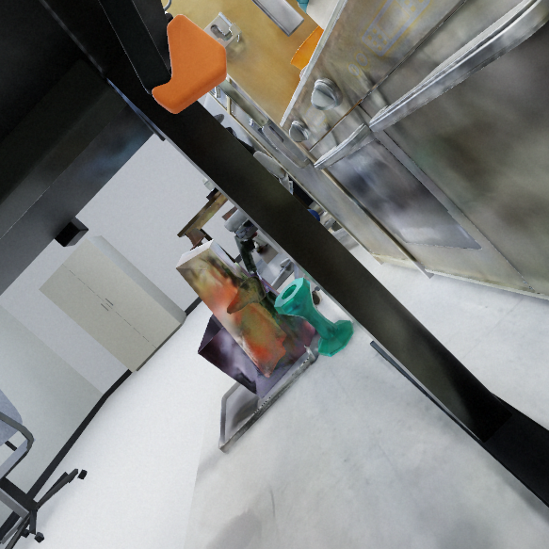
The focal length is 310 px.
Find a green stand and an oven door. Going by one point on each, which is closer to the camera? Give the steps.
Green stand: at (337, 332), depth: about 91.9 cm
Oven door: at (431, 231), depth: about 62.5 cm
Depths: 62.5 < 91.9
Closer to the camera: oven door
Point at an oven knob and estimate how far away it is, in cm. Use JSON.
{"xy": [324, 101], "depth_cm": 49.7}
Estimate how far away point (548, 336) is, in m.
0.480
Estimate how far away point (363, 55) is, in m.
0.388
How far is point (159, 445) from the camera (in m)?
1.458
